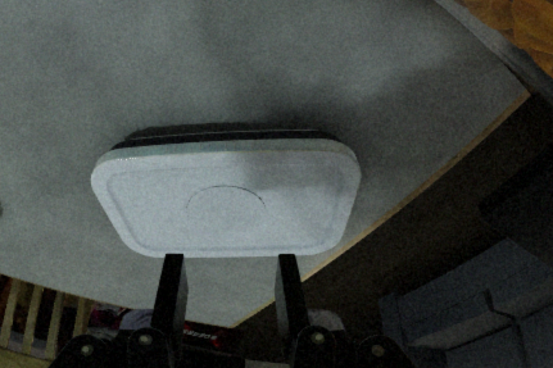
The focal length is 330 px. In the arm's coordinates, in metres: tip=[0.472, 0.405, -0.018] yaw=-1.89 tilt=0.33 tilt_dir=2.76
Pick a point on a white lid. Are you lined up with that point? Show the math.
White lid: pixel (271, 180)
Spot straight below the gripper: (235, 165)
Error right in the picture ≈ 0.020 m
Error up in the picture ≈ -0.012 m
Picture right, in the arm's axes = (cos(yaw), sin(yaw)) = (cos(-1.89), sin(-1.89)) = (-0.314, -0.949)
Picture up, in the arm's axes = (-sin(yaw), cos(yaw)) = (0.949, -0.314)
Move = error right * picture right + error up * picture up = 0.020 * (-0.314, -0.949) + (-0.012) * (0.949, -0.314) = (-0.018, -0.015) m
New position = tip + move = (0.472, 0.405) + (-0.018, -0.015) = (0.454, 0.390) m
Length of the move = sqrt((-0.018)^2 + (-0.015)^2) = 0.023 m
Lined up (within 0.02 m)? 0.023 >= 0.02, so no
